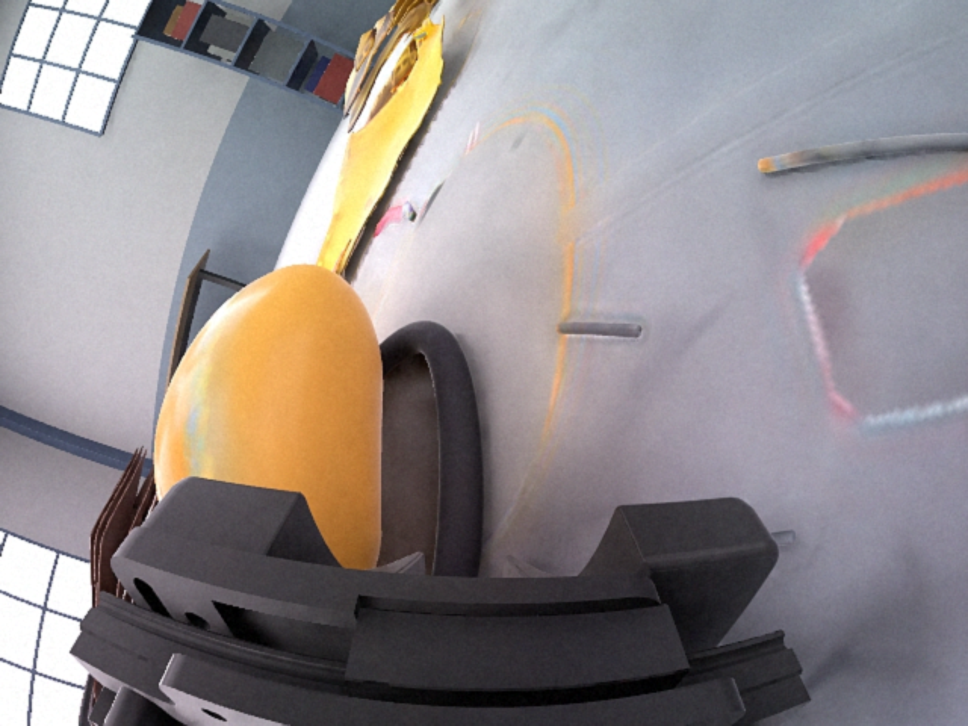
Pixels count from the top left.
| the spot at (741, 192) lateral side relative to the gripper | Right |
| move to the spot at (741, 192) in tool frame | 93 mm right, 131 mm up, 24 mm forward |
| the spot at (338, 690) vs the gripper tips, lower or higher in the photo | Lower |
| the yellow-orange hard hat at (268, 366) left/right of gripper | Left |
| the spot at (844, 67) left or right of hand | Right |
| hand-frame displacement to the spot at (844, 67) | 129 mm right, 184 mm up, 12 mm forward |
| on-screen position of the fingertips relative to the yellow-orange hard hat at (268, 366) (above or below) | Below |
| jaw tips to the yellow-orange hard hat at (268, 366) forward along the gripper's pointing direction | 19 mm |
